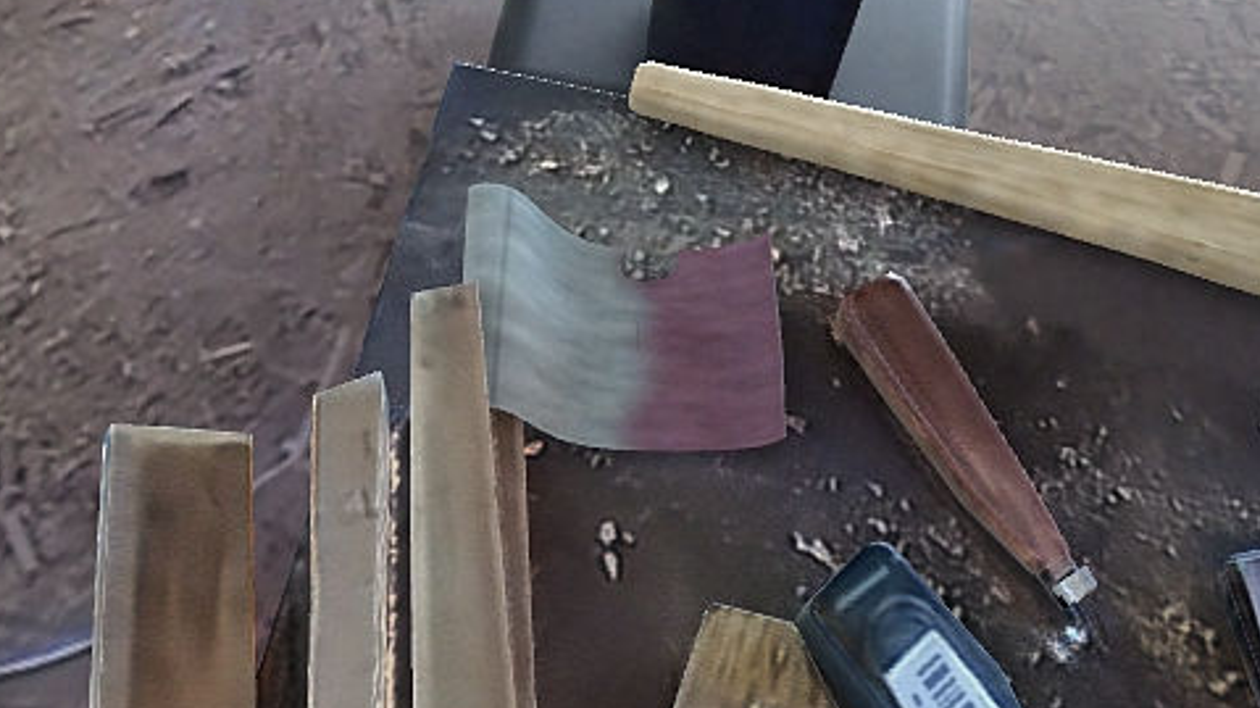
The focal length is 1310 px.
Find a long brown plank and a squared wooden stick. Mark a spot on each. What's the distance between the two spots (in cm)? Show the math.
Long brown plank: pixel (145, 638), depth ≈ 42.1 cm
Squared wooden stick: pixel (353, 543), depth ≈ 44.6 cm
Difference in the image plane ≈ 6.5 cm
Depth difference = 44.6 − 42.1 = 2.5 cm
Straight-line distance = √(difference in the image plane² + depth difference²) = √(6.5² + 2.5²) = 7.0 cm
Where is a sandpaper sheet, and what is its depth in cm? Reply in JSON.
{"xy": [614, 332], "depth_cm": 53.0}
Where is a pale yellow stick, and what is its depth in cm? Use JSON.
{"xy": [1148, 225], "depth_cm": 57.5}
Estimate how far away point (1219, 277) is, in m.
0.582
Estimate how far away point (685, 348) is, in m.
0.533
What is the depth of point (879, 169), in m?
0.581
